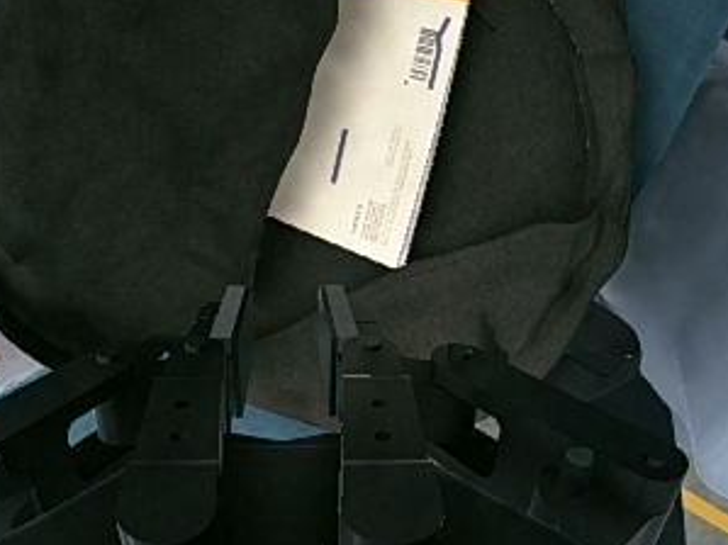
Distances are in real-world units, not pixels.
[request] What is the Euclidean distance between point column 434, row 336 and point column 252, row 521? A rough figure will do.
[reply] About 23 cm
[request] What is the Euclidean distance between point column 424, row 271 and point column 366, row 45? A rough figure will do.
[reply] About 12 cm
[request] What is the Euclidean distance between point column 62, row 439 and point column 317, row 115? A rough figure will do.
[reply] About 22 cm
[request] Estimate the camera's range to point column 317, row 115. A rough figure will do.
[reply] About 27 cm
